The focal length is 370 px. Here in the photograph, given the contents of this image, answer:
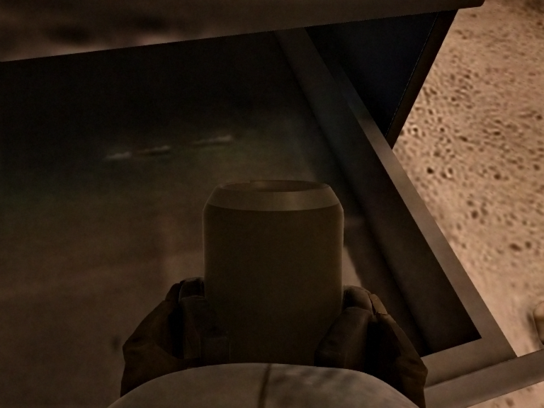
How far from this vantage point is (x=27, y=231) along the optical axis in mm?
394

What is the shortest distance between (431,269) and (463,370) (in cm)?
8.4

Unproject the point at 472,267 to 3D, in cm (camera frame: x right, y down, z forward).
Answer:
(30.5, 9.6, 56.3)

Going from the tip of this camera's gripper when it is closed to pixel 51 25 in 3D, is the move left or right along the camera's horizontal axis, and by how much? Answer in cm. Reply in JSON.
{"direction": "left", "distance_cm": 12.3}

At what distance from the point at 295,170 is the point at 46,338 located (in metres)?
0.31

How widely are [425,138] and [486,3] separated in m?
0.60

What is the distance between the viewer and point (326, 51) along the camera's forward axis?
462mm

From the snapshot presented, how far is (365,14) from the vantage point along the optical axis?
0.25 metres

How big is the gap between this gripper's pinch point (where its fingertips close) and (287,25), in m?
0.17

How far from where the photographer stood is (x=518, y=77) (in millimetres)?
836

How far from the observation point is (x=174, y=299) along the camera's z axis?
0.16 meters

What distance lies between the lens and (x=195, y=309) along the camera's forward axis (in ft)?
0.45

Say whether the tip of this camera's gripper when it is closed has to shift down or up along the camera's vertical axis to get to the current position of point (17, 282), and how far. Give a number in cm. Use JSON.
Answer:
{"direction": "down", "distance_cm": 2.6}

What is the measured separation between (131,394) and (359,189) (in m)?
0.37

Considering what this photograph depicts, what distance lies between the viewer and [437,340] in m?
0.33

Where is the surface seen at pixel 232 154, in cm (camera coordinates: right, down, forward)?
(-5.0, -6.3, 46.9)

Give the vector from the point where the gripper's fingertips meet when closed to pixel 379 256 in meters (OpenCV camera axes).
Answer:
(0.114, 0.006, 0.192)

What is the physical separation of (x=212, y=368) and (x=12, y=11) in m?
0.21

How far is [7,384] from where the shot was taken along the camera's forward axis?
0.31m

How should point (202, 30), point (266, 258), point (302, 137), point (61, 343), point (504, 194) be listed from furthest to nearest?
point (504, 194) → point (302, 137) → point (61, 343) → point (202, 30) → point (266, 258)

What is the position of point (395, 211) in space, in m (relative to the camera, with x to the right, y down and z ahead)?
(0.119, 0.007, 0.356)

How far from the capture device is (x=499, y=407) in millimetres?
457

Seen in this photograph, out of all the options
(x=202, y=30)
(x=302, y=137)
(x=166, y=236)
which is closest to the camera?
(x=202, y=30)

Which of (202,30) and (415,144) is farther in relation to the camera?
(415,144)

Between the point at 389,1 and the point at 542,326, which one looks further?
the point at 542,326

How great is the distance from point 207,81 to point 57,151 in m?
0.22

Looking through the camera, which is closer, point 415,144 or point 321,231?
point 321,231
